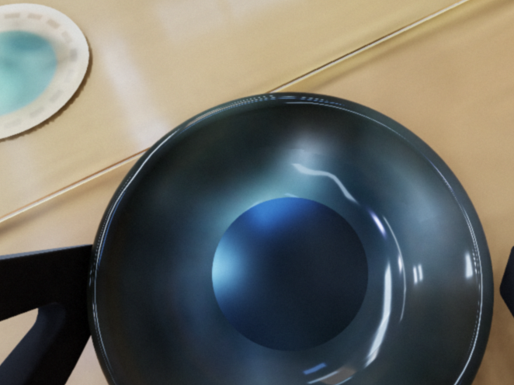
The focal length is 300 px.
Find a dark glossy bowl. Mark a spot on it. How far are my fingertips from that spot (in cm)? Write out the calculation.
Where the fingertips would meet: at (306, 268), depth ≈ 7.4 cm
Dark glossy bowl: at (256, 255), depth ≈ 8.6 cm
Ahead = object depth - fingertip depth = 8.6 - 7.4 = 1.2 cm
Right of the fingertips ≈ -1.4 cm
Down from the fingertips ≈ -0.1 cm
Distance = √(ahead² + right² + down²) = √(1.2² + (-1.4)² + (-0.1)²) = 1.8 cm
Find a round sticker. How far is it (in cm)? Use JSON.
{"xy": [14, 77], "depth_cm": 11.6}
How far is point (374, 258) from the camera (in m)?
0.087
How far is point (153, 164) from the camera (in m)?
0.072
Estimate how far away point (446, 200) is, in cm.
7.4
